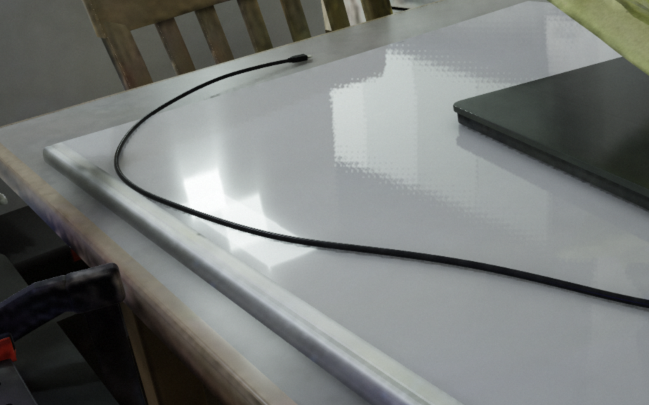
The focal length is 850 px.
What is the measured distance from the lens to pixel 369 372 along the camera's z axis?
362mm

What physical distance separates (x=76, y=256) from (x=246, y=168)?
2.952 ft

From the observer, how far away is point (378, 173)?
1.912 feet

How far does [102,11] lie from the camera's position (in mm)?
1012

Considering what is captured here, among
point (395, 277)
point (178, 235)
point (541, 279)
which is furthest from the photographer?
point (178, 235)

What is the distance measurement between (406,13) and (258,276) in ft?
2.327

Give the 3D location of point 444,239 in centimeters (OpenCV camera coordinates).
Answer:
(6.7, 2.1, 47.5)

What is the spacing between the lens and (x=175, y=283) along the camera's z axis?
49.4 centimetres

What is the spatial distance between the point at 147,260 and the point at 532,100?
11.88 inches

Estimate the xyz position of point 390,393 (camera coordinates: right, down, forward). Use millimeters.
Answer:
(27, 78, 348)

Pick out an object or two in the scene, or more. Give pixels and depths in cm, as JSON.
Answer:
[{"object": "black charging cable", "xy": [519, 274], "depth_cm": 42.0}]

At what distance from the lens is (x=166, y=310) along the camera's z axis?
0.467 metres

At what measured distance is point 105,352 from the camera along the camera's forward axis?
0.497 meters

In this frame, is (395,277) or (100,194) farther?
(100,194)

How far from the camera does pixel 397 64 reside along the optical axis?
84.6cm

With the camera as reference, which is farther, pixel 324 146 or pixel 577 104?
pixel 324 146

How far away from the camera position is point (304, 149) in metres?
0.650

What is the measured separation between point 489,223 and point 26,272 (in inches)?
43.03
